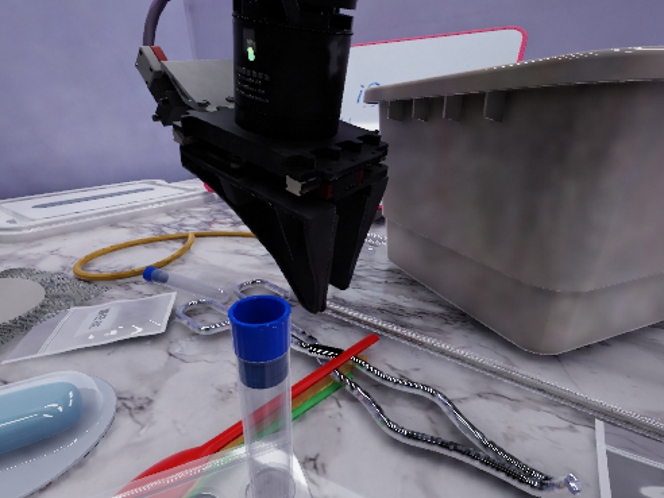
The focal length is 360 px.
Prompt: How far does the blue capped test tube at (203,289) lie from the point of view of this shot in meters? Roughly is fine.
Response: It's roughly 0.26 meters from the lens.

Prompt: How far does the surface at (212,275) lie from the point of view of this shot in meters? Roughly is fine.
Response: It's roughly 0.31 meters from the lens.

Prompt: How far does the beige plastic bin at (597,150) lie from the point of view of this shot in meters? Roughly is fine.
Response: It's roughly 0.15 meters from the lens.

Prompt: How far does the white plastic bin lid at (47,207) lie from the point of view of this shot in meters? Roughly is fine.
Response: It's roughly 0.49 meters from the lens.

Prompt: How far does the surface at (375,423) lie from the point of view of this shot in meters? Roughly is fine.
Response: It's roughly 0.16 meters from the lens.

